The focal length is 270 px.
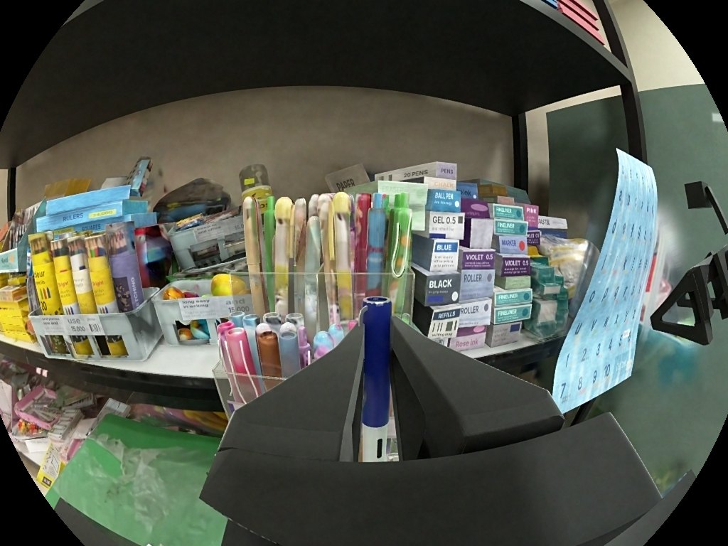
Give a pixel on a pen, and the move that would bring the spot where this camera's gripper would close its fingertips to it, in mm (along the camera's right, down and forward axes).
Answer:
(374,232), offset (2, -53, 79)

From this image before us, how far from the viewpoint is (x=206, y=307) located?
0.330 meters

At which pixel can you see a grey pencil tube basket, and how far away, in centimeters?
(145, 334), 29.0 centimeters

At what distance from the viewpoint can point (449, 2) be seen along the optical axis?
0.275 metres

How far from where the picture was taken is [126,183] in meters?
0.365

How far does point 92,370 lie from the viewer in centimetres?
24.0

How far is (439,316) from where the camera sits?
319 millimetres

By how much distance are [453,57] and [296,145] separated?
50.5cm

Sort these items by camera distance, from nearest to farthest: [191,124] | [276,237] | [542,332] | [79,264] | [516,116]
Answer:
1. [276,237]
2. [79,264]
3. [542,332]
4. [191,124]
5. [516,116]

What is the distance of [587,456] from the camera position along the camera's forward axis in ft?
0.079

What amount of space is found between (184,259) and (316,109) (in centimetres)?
57.8

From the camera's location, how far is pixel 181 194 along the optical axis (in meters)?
0.540

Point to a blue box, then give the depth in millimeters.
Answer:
(110, 193), 307 millimeters

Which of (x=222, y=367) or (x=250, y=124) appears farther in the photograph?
(x=250, y=124)

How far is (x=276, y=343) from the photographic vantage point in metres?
0.141

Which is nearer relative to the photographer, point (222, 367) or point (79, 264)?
point (222, 367)

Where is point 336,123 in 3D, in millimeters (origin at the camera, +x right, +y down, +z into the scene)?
(-83, -455, 730)

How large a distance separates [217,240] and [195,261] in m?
0.063

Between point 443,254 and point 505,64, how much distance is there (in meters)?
0.551

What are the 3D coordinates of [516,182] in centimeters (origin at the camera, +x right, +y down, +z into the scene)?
(55.7, -33.1, 83.6)
